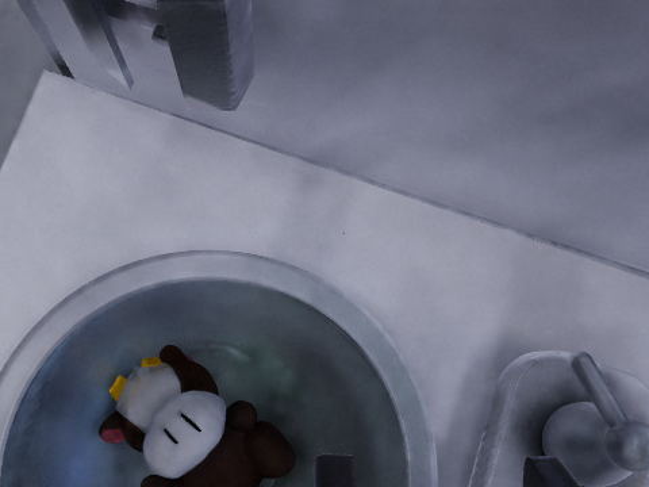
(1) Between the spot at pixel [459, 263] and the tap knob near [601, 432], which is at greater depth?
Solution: The spot at pixel [459, 263] is deeper.
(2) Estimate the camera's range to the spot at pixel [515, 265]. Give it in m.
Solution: Looks like 0.317 metres.
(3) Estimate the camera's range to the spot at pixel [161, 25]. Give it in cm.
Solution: About 23.2 centimetres.
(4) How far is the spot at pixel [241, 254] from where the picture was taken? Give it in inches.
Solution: I'd estimate 12.1 inches.
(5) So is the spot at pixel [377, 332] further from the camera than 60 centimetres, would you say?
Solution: no
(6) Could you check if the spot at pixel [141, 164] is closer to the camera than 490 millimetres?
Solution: yes
